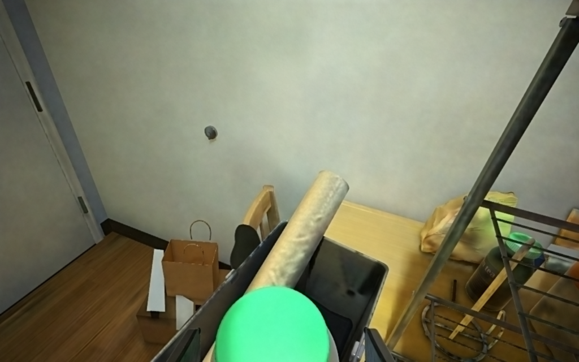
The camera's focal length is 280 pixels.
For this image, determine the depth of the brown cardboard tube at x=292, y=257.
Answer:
306 millimetres or so.
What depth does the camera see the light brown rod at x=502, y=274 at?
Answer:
I'd estimate 480 millimetres.
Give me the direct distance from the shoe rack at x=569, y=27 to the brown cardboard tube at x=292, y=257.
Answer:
Around 325 millimetres, point to point.
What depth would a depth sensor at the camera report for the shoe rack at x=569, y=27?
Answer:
Somewhere near 234 millimetres.
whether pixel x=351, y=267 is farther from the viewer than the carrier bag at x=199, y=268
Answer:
Nope
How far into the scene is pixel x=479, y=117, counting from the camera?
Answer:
Roughly 736 millimetres.
